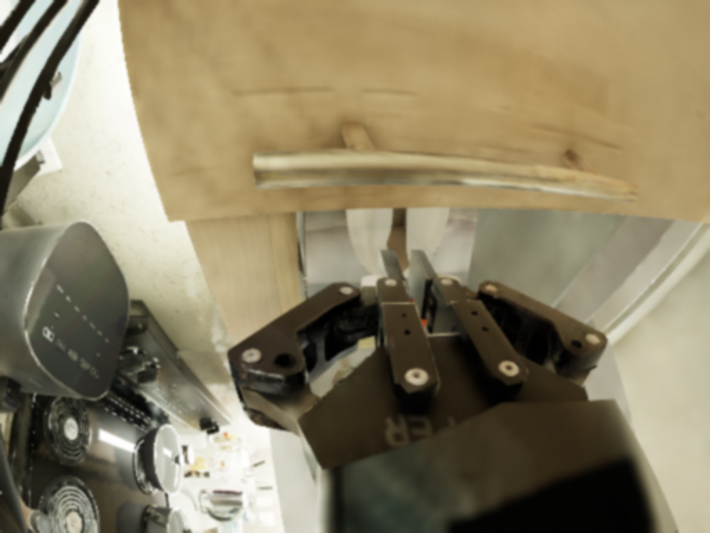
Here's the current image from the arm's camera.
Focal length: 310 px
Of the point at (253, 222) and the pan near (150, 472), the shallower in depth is the point at (253, 222).
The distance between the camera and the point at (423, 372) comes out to 7.3 cm.
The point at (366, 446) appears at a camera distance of 6.1 cm.
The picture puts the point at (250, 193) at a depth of 13.3 cm.
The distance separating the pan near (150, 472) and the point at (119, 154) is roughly 94.2 cm.
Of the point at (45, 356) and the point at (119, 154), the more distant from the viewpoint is the point at (119, 154).
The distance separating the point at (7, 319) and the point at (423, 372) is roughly 48.8 cm.
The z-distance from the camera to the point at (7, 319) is 21.9 cm.
